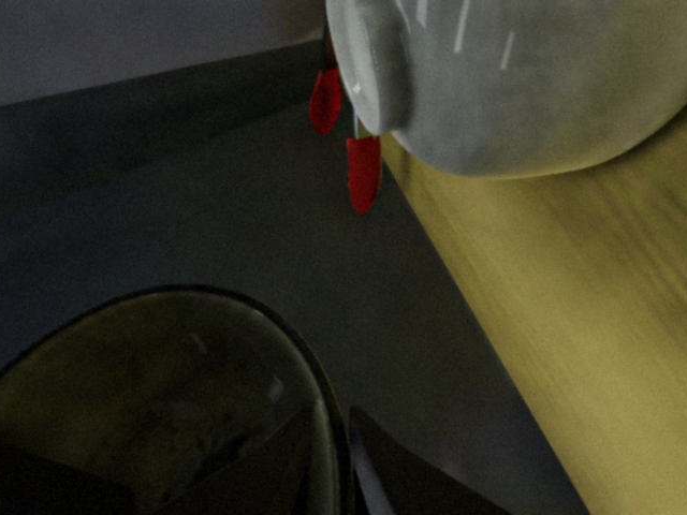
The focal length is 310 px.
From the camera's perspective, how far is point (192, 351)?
11.6 centimetres

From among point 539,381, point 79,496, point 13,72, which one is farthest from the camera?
point 13,72

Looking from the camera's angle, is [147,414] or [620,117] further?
[147,414]

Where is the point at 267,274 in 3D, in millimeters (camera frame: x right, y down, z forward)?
(-78, 17, 311)

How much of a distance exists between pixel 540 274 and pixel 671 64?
120mm

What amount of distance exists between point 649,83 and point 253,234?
30.8 cm

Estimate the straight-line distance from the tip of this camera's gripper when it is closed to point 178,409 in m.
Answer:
0.069

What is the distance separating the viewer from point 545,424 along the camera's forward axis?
0.253 metres

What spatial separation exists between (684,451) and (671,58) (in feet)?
0.496

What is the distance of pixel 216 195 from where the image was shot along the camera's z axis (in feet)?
1.170

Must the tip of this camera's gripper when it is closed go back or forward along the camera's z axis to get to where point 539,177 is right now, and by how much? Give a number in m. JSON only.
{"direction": "forward", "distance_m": 0.054}

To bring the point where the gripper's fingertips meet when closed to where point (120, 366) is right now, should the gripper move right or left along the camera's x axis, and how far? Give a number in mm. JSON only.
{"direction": "left", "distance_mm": 77}

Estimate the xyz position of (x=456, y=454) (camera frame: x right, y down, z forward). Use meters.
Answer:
(0.094, 0.165, 0.265)

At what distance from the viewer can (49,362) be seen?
93 mm

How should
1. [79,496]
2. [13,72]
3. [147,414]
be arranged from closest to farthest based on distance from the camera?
1. [79,496]
2. [147,414]
3. [13,72]

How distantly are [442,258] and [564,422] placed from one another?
0.162 metres

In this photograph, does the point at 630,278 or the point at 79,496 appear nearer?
the point at 79,496

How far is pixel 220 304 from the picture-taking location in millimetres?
100

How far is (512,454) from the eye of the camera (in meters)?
0.263

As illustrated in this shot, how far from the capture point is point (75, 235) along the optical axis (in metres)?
0.334

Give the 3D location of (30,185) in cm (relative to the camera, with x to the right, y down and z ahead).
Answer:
(-44.5, -10.3, 42.1)

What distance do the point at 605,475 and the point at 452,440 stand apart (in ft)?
0.332

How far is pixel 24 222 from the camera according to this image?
0.346m

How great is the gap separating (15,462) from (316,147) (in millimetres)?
389

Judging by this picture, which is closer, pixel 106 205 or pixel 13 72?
pixel 13 72

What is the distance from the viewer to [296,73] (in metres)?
0.412

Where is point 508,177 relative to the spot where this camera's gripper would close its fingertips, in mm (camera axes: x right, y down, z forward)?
(63, -78, 25)
